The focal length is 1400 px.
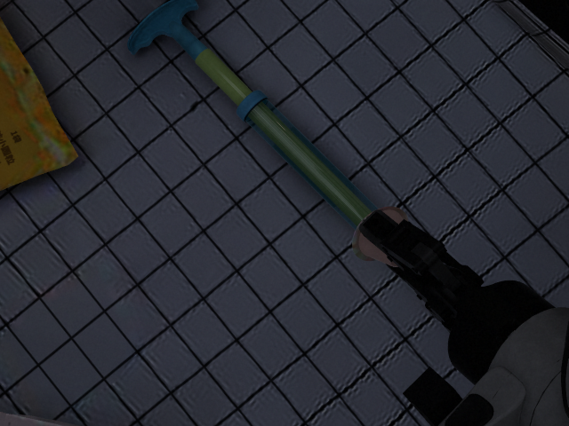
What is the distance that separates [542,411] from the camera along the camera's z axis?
33.99 inches

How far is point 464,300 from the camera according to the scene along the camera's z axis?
36.77 inches

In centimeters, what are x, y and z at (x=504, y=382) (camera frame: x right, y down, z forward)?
(13.9, 10.7, 88.2)

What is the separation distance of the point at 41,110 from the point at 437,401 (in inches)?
21.22

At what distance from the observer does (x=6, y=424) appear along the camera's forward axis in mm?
1158

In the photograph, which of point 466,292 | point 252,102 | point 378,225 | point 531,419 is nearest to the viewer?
point 531,419

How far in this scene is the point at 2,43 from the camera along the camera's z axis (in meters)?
1.282

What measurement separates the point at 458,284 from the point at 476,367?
0.197 feet

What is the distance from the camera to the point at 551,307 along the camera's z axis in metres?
0.923

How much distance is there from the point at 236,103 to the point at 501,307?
42.3cm

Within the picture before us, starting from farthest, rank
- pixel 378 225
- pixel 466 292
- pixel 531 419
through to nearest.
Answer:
1. pixel 378 225
2. pixel 466 292
3. pixel 531 419

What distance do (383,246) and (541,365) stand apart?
6.14 inches

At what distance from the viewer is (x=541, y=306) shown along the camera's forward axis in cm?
91.8

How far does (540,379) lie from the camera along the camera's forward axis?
868 mm

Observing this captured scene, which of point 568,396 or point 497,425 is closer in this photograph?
point 568,396

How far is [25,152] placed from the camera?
4.126 ft

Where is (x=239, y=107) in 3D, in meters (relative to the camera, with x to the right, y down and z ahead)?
(-0.040, -0.094, 1.251)

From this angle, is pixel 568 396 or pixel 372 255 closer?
pixel 568 396

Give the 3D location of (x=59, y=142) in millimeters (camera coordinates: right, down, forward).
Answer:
(-203, -64, 1261)

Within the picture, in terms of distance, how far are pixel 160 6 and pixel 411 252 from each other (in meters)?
0.443

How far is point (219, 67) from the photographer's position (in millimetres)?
1262

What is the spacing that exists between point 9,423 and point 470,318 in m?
0.434

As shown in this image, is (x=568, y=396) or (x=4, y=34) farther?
(x=4, y=34)
